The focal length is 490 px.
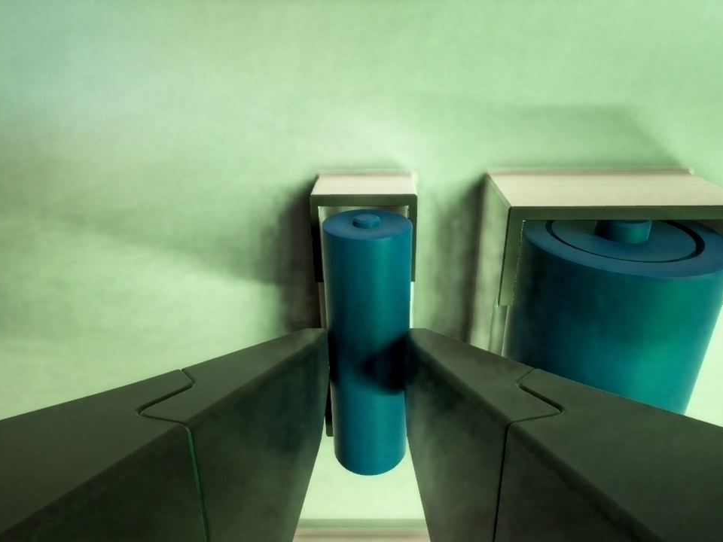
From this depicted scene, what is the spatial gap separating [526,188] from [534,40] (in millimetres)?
25

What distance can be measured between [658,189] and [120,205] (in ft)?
0.327

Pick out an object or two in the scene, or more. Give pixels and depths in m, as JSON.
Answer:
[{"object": "thin blue cylinder", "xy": [366, 244], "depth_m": 0.073}]

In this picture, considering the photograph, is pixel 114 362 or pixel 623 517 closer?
pixel 623 517

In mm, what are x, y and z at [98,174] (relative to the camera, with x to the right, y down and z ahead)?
(-51, -19, 96)

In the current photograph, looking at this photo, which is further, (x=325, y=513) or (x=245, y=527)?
(x=325, y=513)

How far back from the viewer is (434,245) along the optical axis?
100 millimetres

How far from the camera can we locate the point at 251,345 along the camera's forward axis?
4.45 inches

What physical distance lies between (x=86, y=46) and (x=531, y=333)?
9.0cm

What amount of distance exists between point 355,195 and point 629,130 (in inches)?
2.06

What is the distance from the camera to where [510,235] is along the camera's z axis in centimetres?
7.7

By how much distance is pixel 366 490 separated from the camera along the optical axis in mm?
133

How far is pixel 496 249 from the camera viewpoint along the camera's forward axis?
0.275 ft

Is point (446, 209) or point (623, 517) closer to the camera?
point (623, 517)

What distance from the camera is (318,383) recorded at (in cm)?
7.7

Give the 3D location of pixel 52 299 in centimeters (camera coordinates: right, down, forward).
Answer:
(-6.7, 0.6, 10.9)

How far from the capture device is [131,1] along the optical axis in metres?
0.083

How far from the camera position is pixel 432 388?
0.060 metres
